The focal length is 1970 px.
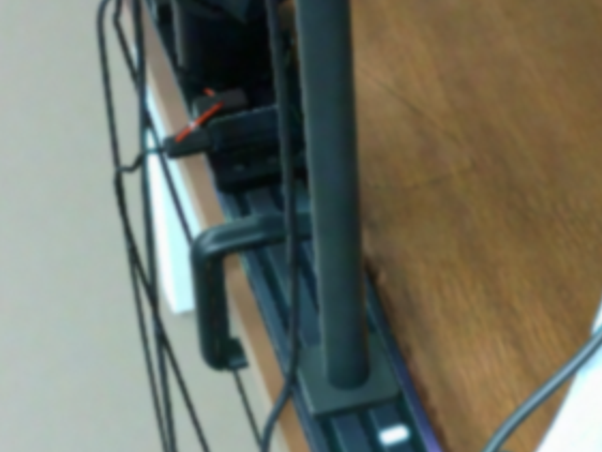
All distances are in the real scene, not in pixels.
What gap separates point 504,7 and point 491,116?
0.337 ft

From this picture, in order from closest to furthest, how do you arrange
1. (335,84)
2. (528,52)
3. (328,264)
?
1. (335,84)
2. (328,264)
3. (528,52)

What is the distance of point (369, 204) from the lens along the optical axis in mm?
1145

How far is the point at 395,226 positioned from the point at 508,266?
71mm

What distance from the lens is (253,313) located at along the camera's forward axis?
1089 mm

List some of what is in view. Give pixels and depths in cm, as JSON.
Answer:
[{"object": "black cable", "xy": [283, 114], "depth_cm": 90.8}]

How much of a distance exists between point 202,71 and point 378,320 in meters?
0.197

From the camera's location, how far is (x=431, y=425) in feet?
3.384

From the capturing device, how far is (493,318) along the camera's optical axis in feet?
3.548

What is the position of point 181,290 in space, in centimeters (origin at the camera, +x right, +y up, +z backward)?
(-12.5, -6.7, -205.2)

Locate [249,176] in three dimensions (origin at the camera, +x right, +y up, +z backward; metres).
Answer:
(-0.029, 0.028, -1.114)

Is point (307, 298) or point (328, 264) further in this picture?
point (307, 298)

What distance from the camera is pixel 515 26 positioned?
1.250 meters

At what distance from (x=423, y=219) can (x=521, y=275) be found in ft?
0.230

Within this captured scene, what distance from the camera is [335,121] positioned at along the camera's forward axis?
0.872m

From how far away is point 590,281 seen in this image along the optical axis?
109.8 cm

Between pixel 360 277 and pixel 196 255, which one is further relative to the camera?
pixel 196 255

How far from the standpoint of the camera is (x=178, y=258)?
2.017 m
